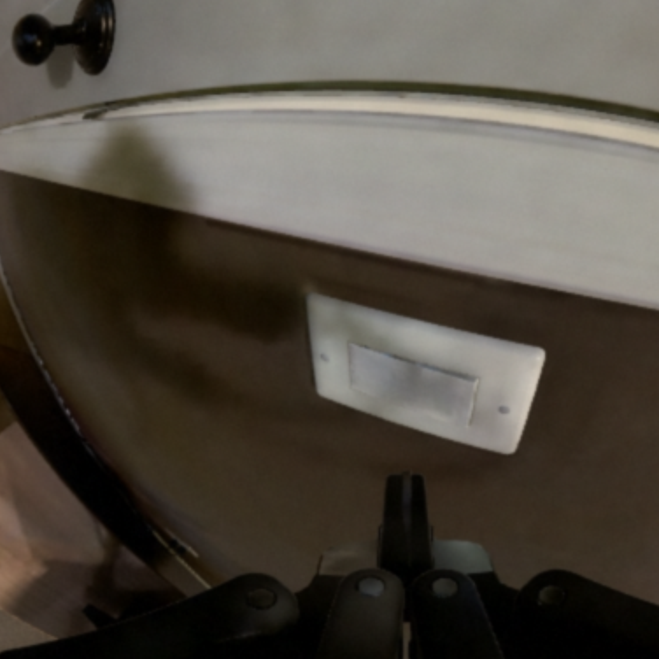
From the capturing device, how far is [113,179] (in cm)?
25.3

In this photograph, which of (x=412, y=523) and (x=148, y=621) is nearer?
(x=148, y=621)

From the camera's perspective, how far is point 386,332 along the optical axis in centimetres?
18.5

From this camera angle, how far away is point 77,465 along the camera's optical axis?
1.226 m

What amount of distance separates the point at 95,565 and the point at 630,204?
4.054 feet

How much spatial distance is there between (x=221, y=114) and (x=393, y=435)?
0.201 metres

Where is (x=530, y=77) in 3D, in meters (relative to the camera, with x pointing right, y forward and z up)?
(0.065, 0.102, 0.082)

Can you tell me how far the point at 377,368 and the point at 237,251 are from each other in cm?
10.1

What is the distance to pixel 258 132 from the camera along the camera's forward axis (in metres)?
0.168

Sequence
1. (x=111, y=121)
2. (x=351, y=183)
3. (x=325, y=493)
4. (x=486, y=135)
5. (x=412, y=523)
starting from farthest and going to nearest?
(x=325, y=493)
(x=111, y=121)
(x=351, y=183)
(x=486, y=135)
(x=412, y=523)

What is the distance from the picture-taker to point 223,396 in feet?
1.081

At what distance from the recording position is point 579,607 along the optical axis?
1.88 inches

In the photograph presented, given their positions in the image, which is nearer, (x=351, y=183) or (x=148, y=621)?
(x=148, y=621)

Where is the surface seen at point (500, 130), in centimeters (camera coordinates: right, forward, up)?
(5.7, 11.4, 6.6)

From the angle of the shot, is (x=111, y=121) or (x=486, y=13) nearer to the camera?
(x=486, y=13)

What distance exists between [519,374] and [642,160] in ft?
0.329

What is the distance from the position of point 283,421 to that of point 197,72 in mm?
236

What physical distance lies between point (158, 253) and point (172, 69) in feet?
0.429

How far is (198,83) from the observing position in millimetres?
179

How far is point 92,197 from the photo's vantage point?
302 millimetres

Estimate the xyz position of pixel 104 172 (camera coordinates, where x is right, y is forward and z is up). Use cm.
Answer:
(-17.6, 25.7, 10.6)

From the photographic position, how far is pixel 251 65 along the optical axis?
0.157 metres

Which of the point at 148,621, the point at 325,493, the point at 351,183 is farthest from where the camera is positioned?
the point at 325,493
